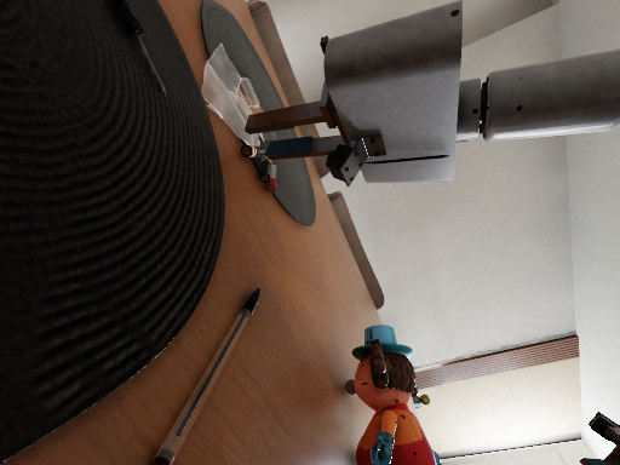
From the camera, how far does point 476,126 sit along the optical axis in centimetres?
22.3

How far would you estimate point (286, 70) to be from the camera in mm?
851

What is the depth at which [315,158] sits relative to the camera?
89.3 centimetres

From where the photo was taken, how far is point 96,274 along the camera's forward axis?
13.1 centimetres

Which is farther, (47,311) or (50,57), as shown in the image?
(50,57)

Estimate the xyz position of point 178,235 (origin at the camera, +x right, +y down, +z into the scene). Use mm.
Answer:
(-86, 2, 192)

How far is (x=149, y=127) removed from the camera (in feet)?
0.660

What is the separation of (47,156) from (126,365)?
3.84 inches

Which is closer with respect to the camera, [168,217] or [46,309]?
[46,309]

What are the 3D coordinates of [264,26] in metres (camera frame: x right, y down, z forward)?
(-0.120, -0.547, 0.779)

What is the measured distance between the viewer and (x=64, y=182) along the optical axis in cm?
13.2

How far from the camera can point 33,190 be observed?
0.389 ft

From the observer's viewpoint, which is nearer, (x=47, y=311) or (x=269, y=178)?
(x=47, y=311)

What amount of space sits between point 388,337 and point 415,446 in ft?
0.421

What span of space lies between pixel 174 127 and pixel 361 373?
0.368 metres

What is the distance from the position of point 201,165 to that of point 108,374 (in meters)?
0.173

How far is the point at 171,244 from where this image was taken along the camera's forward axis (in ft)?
0.600
